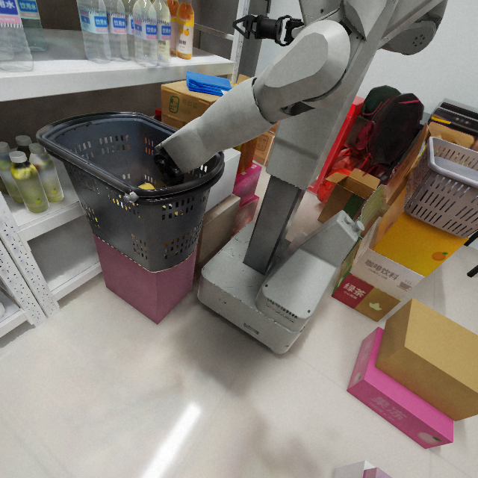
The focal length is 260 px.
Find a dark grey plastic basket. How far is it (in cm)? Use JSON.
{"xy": [59, 139], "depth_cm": 75.5}
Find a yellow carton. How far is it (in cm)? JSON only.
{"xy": [400, 244], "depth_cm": 114.6}
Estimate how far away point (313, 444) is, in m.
0.970
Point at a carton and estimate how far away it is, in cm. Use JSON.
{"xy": [378, 272], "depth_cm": 127.4}
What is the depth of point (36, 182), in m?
0.814
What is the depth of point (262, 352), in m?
1.183
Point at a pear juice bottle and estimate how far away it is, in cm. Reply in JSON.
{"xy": [28, 181], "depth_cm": 79.3}
